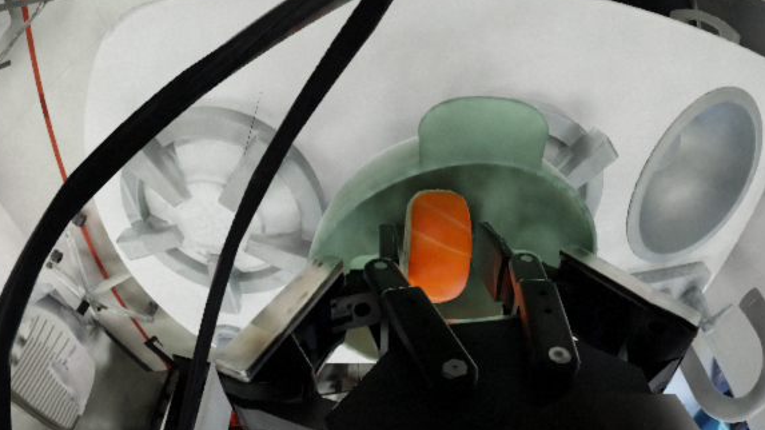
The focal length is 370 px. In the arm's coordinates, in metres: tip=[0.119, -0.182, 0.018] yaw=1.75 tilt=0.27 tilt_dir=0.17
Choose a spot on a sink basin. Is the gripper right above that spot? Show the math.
Sink basin: pixel (708, 131)
Spot straight below the gripper: (431, 231)
Error right in the picture ≈ 0.276 m
Error up in the picture ≈ 0.031 m
Picture right, in the arm's axes = (cos(yaw), sin(yaw)) = (cos(1.75), sin(1.75)) = (-0.178, 0.984)
Picture up, in the arm's axes = (-sin(yaw), cos(yaw)) = (-0.984, -0.178)
Move = error right × picture right + error up × picture up = 0.276 × (-0.178, 0.984) + 0.031 × (-0.984, -0.178) = (-0.080, 0.266) m
Goal = tip + move = (0.119, -0.182) + (-0.080, 0.266) = (0.039, 0.084) m
Distance to move = √((-0.080)² + 0.266²) = 0.278 m
Lined up (within 0.02 m)? 0.278 ≥ 0.02, so no
